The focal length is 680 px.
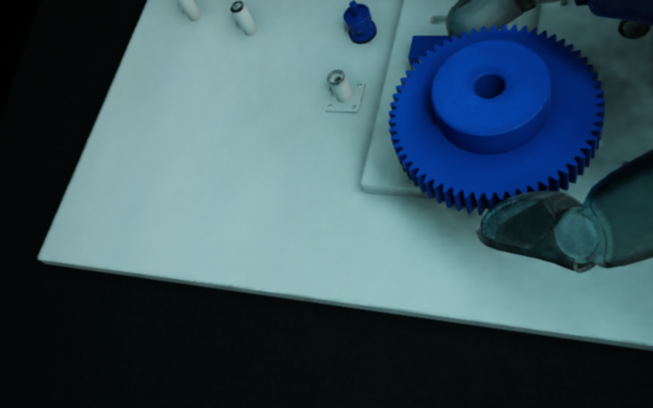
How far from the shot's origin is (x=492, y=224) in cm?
18.2

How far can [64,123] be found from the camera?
1.265ft

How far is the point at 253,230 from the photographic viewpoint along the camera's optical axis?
30.9 centimetres

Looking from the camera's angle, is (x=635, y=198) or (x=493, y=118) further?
(x=493, y=118)

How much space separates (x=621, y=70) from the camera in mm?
282

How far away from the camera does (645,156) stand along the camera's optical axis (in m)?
0.153

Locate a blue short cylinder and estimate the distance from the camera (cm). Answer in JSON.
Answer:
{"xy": [353, 17], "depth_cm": 33.2}

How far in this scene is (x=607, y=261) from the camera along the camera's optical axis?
0.525ft

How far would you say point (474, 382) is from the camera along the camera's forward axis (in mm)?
258

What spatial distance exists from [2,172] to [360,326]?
231 millimetres

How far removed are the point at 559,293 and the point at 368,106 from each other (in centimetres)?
12.3

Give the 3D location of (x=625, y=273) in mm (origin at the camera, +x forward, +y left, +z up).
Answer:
(254, -112, -26)

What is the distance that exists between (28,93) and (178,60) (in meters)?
0.103

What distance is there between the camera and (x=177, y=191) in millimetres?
332

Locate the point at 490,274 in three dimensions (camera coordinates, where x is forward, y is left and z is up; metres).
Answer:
(0.268, -0.065, -0.028)

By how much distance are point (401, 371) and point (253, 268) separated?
0.260 feet

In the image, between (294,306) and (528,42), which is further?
(294,306)

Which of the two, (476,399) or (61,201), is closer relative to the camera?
(476,399)
